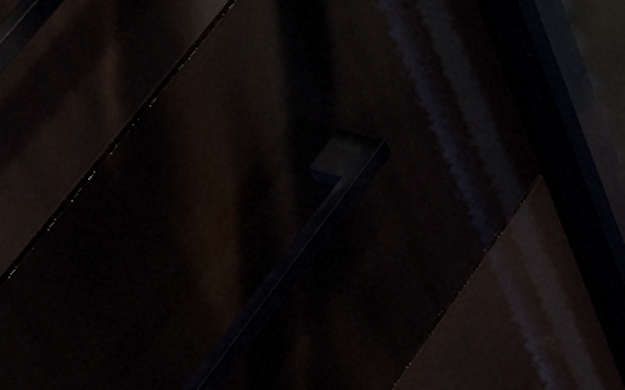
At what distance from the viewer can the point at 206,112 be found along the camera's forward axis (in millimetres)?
1027

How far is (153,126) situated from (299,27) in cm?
9.9

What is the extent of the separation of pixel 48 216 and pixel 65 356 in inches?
2.53

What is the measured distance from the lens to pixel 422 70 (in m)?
1.15

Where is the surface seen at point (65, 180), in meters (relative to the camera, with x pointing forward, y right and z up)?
(0.966, -0.100, 0.006)

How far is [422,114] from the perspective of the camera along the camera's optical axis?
3.788 feet

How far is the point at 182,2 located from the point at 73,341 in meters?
0.15

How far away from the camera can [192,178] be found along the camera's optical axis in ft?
3.38

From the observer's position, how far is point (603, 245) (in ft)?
4.22

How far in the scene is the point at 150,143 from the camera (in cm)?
100.2

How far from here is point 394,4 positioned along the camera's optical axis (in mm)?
1118

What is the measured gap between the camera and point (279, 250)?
108.8cm

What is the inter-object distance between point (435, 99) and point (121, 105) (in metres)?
0.23

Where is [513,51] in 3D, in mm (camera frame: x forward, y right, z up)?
(1197, 100, 72)

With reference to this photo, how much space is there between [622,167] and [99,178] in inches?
13.48

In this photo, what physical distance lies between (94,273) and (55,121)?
7.4cm

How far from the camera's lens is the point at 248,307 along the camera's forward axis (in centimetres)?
104.3

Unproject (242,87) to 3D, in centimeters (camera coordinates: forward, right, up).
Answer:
(104.2, -3.1, 4.7)
